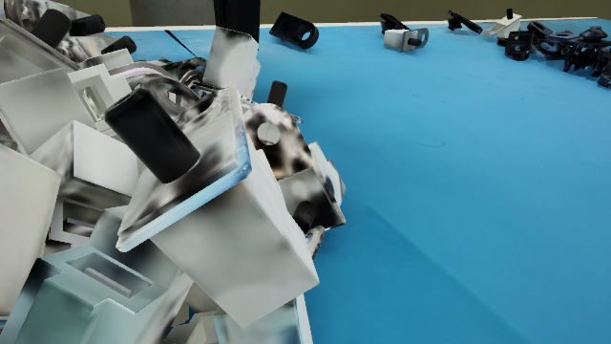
**Question:** Is the separation between the white switch at (236, 197) and the camera under 3 centimetres?
**Answer:** nope

**Question:** Checking: how far is the black elongated component at (290, 32) from my camera right now?
**Answer:** 30.9 centimetres

**Question:** Which object lies further away from the lens, the white component at (397, 39) or the spot at pixel (279, 155)?
**Answer:** the white component at (397, 39)

**Question:** how far the spot at pixel (307, 337) from the black elongated component at (290, 32)
**Answer:** 28.3 centimetres

**Question:** Taking 3 centimetres as the threshold, is the spot at pixel (307, 337) beyond it from the camera?
**Answer:** yep

